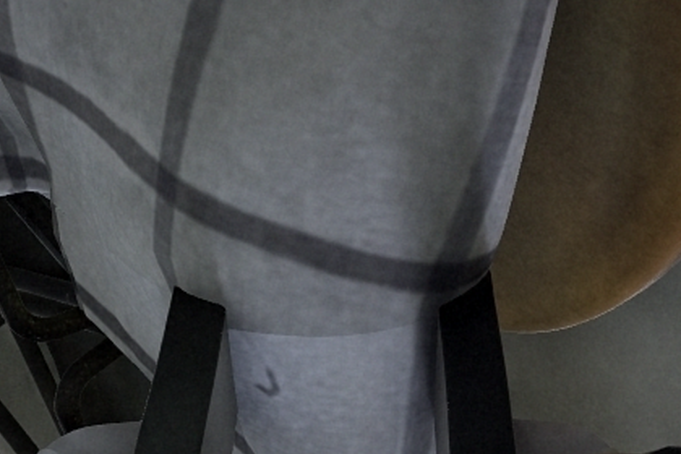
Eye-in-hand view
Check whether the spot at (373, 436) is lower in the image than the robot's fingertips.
yep
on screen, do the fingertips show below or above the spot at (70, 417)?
above
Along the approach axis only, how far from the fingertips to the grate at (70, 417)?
0.145 m
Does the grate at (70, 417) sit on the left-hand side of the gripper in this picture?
yep
